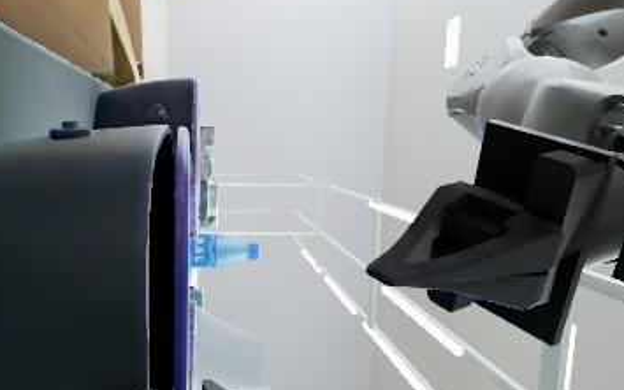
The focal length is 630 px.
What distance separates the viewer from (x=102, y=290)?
0.585ft

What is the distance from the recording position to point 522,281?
314 mm

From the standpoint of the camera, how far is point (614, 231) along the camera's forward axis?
1.150 ft

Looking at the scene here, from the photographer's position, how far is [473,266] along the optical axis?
0.299 m

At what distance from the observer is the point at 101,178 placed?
0.622 feet

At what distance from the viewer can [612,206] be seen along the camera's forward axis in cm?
35.0

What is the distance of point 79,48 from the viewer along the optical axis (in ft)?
3.124

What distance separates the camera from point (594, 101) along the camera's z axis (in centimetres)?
46.1
